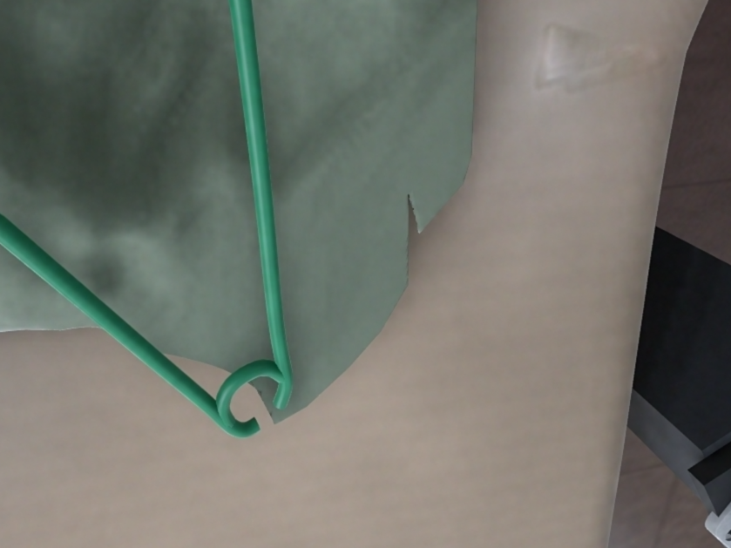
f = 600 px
<question>How long would a straight line from point x=312, y=235 to point x=612, y=27 be? Give it in m. Use a full sentence.</question>
<answer>As the crow flies, point x=312, y=235 to point x=612, y=27 is 0.184 m.</answer>
<question>Quick sanity check: point x=134, y=326 more than 0.6 m out from the camera?</question>
<answer>No</answer>
<question>how far away is point x=561, y=36 from the camera in this shot
Give it in m. Use a full sentence.</question>
<answer>The distance between the lens and point x=561, y=36 is 0.299 m.</answer>
<question>Taking 0.41 m as the threshold, is point x=226, y=212 beyond it from the camera?</question>
<answer>No</answer>
<question>How far would I have to move to get from point x=544, y=82 to point x=134, y=326 in a straight line? Give it in m. Use a full sentence.</question>
<answer>The estimated distance from point x=134, y=326 to point x=544, y=82 is 0.236 m.</answer>
<question>Let me know the depth of point x=544, y=82. Give it in m. Use a full sentence.</question>
<answer>The depth of point x=544, y=82 is 0.309 m.</answer>
